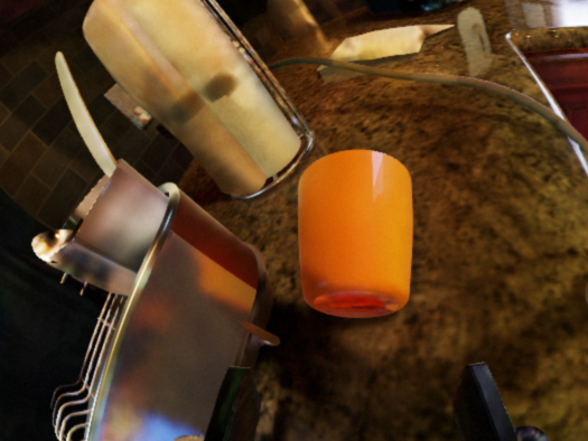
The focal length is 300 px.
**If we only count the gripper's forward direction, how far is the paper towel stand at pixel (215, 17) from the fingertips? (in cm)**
22.5 cm.

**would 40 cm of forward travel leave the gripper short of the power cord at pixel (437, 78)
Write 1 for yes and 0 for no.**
0

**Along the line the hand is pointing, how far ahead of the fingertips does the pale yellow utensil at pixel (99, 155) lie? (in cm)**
6.1 cm.

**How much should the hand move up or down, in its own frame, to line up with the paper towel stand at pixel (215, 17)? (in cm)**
Up: 18.6 cm.

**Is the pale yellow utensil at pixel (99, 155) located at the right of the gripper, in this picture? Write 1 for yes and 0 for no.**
0

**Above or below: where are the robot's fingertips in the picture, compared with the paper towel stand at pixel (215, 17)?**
Below.

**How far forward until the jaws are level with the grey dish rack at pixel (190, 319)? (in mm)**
29 mm.

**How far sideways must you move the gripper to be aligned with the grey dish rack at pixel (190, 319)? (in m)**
Left: 0.076 m.

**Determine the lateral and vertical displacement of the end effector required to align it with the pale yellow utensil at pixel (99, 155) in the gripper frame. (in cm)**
Left: 13.4 cm and up: 7.4 cm.

